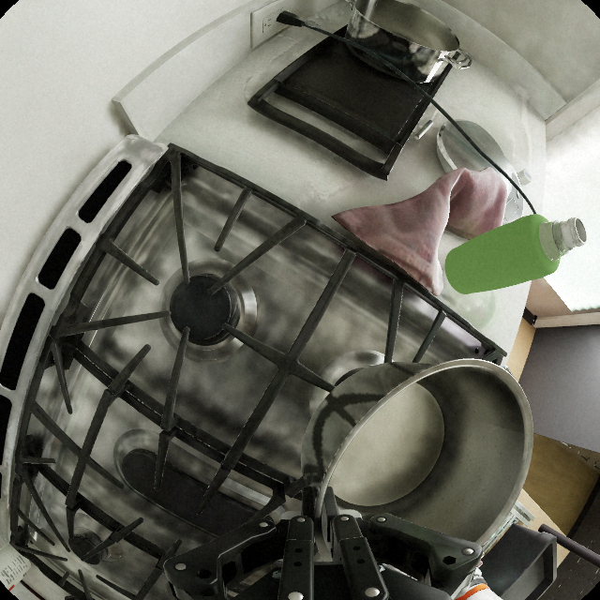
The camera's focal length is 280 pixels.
(1) camera to the green bottle at pixel (484, 265) longer than camera to the black griddle tray at pixel (323, 81)? (Y/N)
Solution: N
(2) camera to the point at (114, 62) longer than camera to the point at (274, 28)? (Y/N)
Solution: N
(3) camera to the point at (17, 379) longer than camera to the steel pan at pixel (414, 50)? (Y/N)
Solution: N
(4) camera to the pink cloth at pixel (480, 206) longer than camera to the point at (317, 589)? (Y/N)
Solution: Y
(5) How far off is the pink cloth at pixel (480, 206) from the green bottle at pixel (484, 265)?
Solution: 10.7 cm
(6) What's the z-distance of the point at (299, 271) from the camera?
Solution: 35.8 cm
